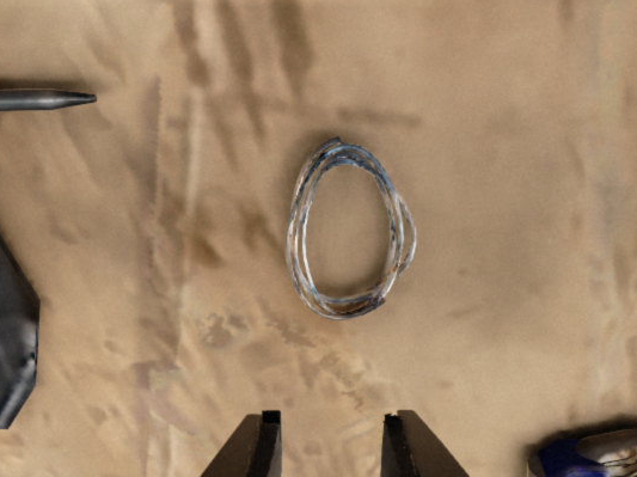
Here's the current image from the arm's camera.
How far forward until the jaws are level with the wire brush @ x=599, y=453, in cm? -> 5.5 cm
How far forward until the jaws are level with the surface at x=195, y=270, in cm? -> 6.2 cm
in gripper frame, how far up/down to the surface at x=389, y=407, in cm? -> down: 5.0 cm
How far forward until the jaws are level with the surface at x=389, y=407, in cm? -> 6.4 cm
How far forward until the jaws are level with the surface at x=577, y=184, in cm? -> 6.2 cm
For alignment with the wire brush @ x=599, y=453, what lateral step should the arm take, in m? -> right: 0.074 m
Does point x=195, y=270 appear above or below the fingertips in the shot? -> above
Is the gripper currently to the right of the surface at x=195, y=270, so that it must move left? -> yes
